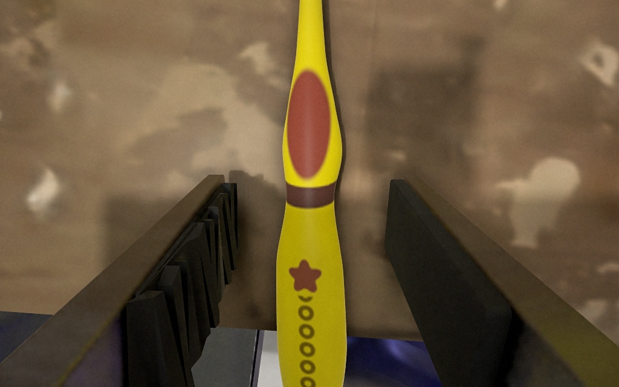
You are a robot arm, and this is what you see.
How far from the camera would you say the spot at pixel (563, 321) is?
35 mm
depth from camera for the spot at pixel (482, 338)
39 mm
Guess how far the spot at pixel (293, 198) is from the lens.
83 mm
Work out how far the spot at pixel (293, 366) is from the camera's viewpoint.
89 mm
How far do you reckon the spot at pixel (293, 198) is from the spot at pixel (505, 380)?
56 mm
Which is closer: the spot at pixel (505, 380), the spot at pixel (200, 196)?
the spot at pixel (505, 380)
